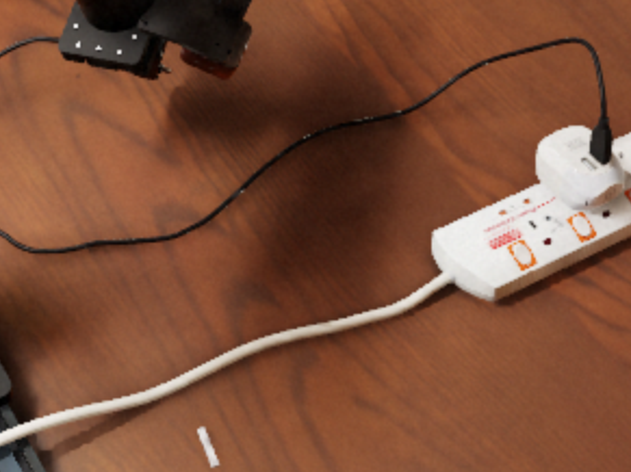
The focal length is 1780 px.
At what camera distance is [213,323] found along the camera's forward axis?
1269 millimetres

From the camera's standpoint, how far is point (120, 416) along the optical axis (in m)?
1.21

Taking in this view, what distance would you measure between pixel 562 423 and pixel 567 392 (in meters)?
0.03

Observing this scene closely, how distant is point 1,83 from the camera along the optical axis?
143.2 centimetres

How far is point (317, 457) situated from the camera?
3.919ft

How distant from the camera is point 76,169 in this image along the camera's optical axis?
1.37 m

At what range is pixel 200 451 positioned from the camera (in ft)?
3.92

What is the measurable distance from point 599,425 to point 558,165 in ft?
0.66

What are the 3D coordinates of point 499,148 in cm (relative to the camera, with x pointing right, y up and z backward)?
(14.4, 6.9, -139.7)

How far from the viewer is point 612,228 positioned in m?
1.31

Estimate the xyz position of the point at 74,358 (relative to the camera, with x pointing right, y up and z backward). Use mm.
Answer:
(-168, -86, -1245)

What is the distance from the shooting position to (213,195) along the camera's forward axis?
1.35 meters
